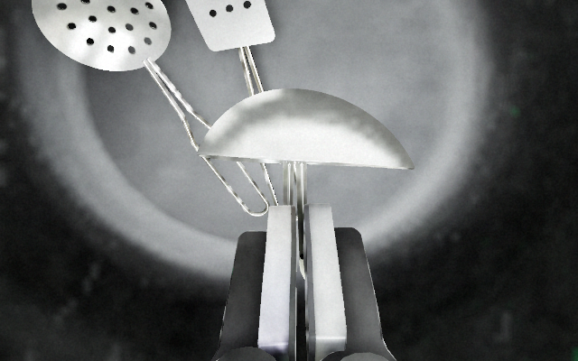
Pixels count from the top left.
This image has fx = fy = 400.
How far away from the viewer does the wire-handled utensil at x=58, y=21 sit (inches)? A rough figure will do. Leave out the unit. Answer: 6
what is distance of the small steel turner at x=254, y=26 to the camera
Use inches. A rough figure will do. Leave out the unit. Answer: 7
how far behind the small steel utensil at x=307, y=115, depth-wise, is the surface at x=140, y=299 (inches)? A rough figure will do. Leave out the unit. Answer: 7
